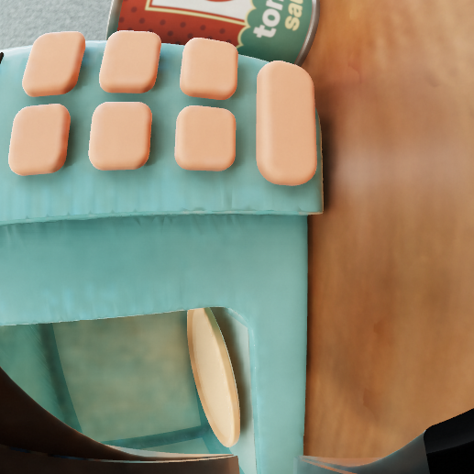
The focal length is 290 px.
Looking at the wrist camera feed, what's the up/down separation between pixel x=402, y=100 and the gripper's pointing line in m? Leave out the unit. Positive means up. 0.109
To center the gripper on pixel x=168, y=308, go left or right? left
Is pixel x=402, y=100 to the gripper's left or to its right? right
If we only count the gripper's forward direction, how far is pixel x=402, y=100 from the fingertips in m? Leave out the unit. 0.006
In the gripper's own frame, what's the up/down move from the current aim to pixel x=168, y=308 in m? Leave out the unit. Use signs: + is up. 0.046
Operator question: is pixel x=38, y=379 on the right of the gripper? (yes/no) No
